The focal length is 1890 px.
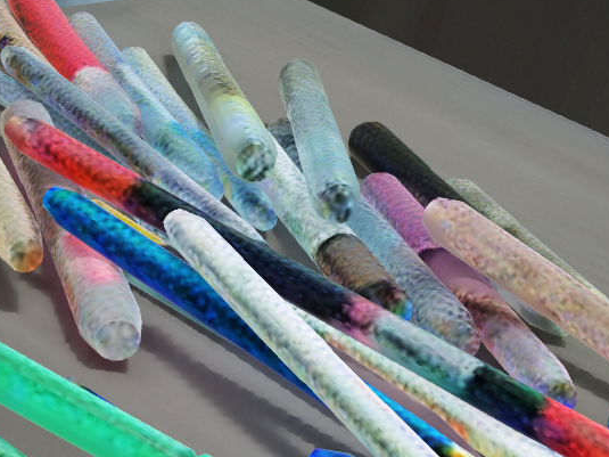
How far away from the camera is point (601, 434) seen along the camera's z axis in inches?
13.15

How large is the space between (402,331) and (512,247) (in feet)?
0.228

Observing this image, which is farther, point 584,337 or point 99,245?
point 584,337

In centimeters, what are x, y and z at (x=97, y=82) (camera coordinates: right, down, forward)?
(-5.2, -3.6, 47.1)

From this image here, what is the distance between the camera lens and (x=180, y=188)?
1.309 ft

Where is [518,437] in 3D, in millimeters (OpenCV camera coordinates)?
(38, 37, 341)

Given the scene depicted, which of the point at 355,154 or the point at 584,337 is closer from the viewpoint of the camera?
the point at 584,337

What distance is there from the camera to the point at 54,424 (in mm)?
277

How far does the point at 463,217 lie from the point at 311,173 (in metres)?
0.036

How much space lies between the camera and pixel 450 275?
42.3 cm

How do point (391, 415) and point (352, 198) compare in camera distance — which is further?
point (352, 198)

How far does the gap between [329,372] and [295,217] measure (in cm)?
12.0

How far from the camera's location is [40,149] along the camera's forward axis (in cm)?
38.6

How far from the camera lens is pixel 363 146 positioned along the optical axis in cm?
51.0

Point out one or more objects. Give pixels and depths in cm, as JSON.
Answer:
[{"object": "pale blue-green pen", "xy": [310, 137], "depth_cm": 44.7}, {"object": "white pen", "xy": [248, 292], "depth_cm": 32.8}, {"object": "pinkish beige pen", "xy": [442, 220], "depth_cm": 42.1}]

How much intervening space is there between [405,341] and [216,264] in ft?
0.132

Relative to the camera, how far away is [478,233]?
0.416 metres

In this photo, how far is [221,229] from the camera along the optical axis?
36.9cm
